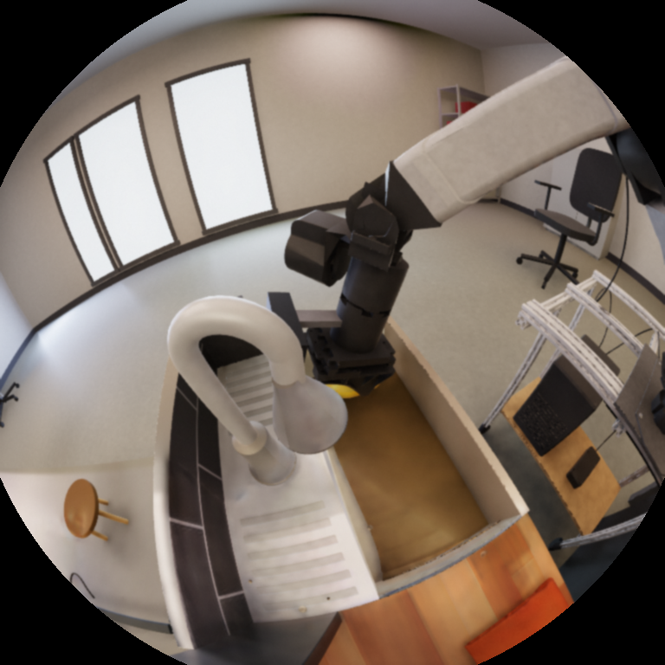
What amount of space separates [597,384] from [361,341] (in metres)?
0.342

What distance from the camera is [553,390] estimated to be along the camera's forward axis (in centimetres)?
41.8

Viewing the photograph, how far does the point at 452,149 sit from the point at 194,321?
7.01 inches

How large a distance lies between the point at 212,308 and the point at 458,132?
17.4 centimetres

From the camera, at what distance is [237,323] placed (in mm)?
103

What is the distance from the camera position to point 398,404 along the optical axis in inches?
14.56

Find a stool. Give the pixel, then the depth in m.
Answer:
(119, 519), 0.499 m

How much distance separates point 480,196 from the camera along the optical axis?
12.9 centimetres

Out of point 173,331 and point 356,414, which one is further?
point 356,414

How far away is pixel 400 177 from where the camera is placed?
5.56 inches

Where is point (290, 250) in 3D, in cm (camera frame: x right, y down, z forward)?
(-4.3, -8.3, 24.3)

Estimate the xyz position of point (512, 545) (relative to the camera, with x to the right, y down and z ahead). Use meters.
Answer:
(0.173, 0.206, 0.132)

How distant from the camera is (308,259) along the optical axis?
0.238 meters

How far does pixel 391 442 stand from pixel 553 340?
288 millimetres

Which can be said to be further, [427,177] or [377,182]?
[377,182]

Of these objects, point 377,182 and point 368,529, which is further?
point 368,529

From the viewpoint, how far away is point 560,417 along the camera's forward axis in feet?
1.306

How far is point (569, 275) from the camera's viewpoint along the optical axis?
48.37 inches
